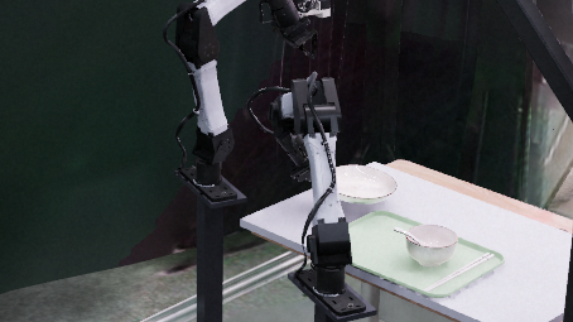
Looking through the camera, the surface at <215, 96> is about 3.55 m away.
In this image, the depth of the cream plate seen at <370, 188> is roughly 3.58 m.
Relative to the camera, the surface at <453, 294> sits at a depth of 3.18 m.
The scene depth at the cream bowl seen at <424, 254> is 3.25 m.
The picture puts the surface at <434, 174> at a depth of 3.83 m.
